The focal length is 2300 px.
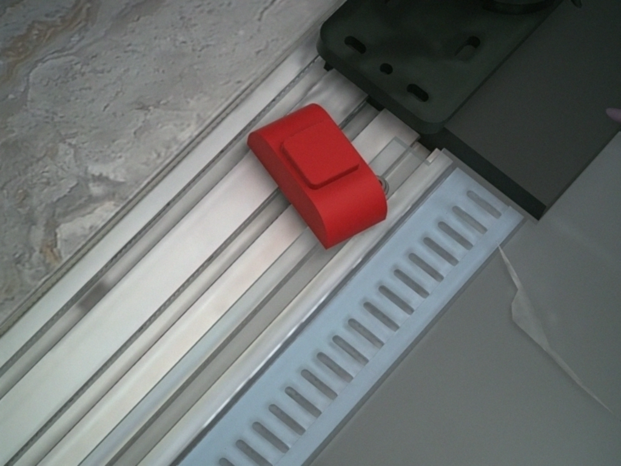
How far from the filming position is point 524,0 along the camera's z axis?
104.2 centimetres

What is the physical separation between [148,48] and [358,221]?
0.127 meters

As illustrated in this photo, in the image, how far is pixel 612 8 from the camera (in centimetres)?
106.9

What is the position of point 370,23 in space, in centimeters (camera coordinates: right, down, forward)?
(2.7, -9.4, 103.2)

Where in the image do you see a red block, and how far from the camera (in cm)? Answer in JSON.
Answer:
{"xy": [298, 140], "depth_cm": 99.4}

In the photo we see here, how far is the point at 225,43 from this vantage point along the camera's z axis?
1040 mm

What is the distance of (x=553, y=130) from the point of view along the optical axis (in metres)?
1.031

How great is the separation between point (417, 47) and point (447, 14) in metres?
0.024

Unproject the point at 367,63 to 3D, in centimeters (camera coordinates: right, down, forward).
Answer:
(2.5, -7.5, 102.1)

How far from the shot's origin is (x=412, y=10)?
1039 millimetres

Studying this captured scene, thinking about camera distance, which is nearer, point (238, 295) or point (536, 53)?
point (238, 295)

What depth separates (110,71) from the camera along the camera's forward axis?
102.2cm

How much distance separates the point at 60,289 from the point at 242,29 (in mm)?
158

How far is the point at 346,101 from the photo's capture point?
1040mm

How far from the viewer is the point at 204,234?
3.260ft

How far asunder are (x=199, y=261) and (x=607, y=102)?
203mm
